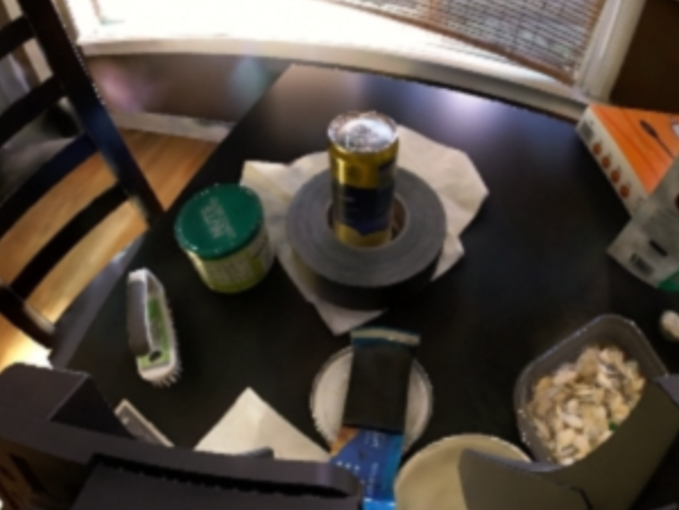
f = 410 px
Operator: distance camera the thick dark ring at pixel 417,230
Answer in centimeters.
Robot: around 37.4 cm
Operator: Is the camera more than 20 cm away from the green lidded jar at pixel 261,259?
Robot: yes
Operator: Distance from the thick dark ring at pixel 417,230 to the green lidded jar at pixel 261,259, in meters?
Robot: around 0.151 m
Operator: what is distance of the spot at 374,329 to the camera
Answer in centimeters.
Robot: around 28.6 cm
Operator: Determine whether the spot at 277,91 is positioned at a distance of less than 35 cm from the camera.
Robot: no
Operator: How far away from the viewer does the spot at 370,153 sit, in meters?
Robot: around 0.295 m
